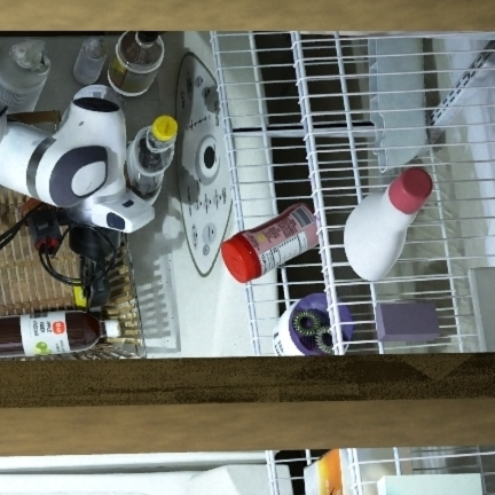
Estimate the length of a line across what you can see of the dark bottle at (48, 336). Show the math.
Real span ≈ 6.1 cm
Edge pixels: (46, 312), (50, 353)
Span in the image = √((50 - 46)² + (353 - 312)²) = 41 px
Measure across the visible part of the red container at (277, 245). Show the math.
Real span ≈ 6.0 cm
Edge pixels: (271, 220), (290, 258)
Span in the image = √((290 - 271)² + (258 - 220)²) = 42 px
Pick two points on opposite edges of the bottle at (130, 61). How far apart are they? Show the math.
Real span ≈ 7.3 cm
Edge pixels: (112, 55), (156, 71)
Span in the image = √((156 - 112)² + (71 - 55)²) = 47 px
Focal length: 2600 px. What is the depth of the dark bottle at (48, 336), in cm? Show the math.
Depth = focal length · real span / span in the image = 2600 · 6.1 / 41 = 386.8 cm
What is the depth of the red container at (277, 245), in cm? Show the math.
Depth = focal length · real span / span in the image = 2600 · 6.0 / 42 = 371.4 cm
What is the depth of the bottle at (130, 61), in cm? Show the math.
Depth = focal length · real span / span in the image = 2600 · 7.3 / 47 = 403.8 cm
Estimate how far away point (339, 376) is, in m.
2.172
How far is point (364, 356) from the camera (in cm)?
218.0
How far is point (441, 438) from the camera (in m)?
2.315
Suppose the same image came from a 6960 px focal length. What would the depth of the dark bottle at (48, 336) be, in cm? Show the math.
Depth = focal length · real span / span in the image = 6960 · 6.1 / 41 = 1035.5 cm
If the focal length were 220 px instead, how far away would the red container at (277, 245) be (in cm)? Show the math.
Depth = focal length · real span / span in the image = 220 · 6.0 / 42 = 31.4 cm
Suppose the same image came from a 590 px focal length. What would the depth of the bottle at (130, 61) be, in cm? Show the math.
Depth = focal length · real span / span in the image = 590 · 7.3 / 47 = 91.6 cm
